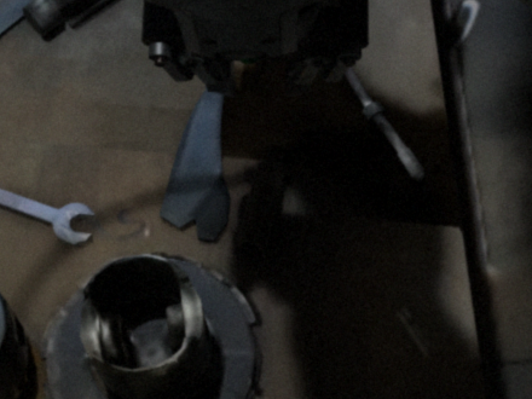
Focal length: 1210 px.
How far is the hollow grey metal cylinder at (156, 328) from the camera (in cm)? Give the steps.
True size ~ 5.7 cm
Opposite edges: (88, 356), (202, 310)
Size in the image = sqrt((202 - 88)**2 + (356 - 310)**2) = 123 px
Depth = focal length * true size / size in the image = 1210 * 5.7 / 123 = 56.1 cm
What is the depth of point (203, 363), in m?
0.574
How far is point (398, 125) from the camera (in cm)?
65.5
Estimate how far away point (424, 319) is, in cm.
59.5
